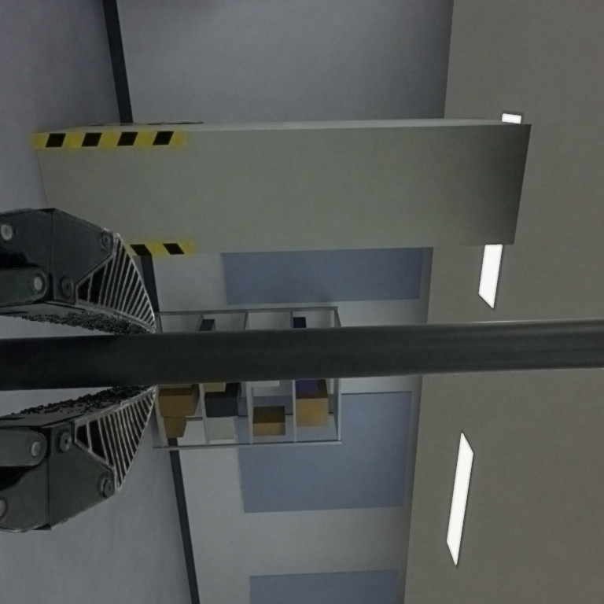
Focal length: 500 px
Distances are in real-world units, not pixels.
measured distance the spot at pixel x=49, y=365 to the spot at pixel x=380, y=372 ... 109 mm
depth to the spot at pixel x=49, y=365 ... 164 mm
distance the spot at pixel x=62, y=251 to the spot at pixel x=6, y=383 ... 63 mm
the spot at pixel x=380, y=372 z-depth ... 170 mm
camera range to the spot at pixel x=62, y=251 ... 131 mm
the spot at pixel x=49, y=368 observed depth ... 164 mm
